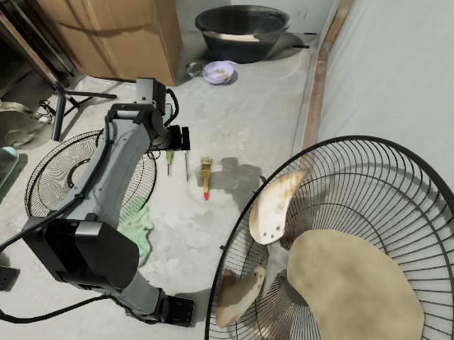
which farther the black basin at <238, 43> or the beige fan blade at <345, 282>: the black basin
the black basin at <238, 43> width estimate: 42.2 cm
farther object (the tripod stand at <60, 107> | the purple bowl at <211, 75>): the purple bowl
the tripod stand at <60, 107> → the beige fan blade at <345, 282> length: 121.6 cm
